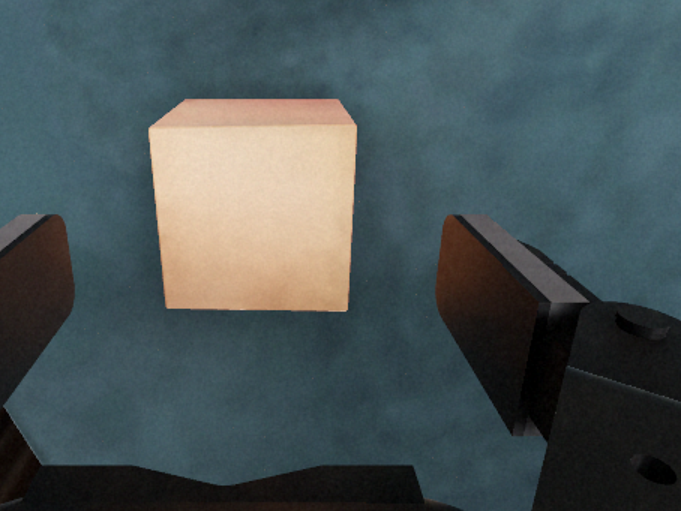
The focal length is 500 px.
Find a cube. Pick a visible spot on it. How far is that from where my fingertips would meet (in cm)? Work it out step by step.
Where the fingertips would meet: at (254, 253), depth ~ 10.7 cm
Cube: at (257, 209), depth ~ 12.7 cm
Ahead = object depth - fingertip depth = 12.7 - 10.7 = 2.0 cm
Right of the fingertips ~ 0.0 cm
Down from the fingertips ~ -0.9 cm
Total distance = sqrt(ahead**2 + right**2 + down**2) = sqrt(2.0**2 + 0.0**2 + (-0.9)**2) = 2.2 cm
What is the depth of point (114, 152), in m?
0.173
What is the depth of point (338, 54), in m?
0.162
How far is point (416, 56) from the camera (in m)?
0.162
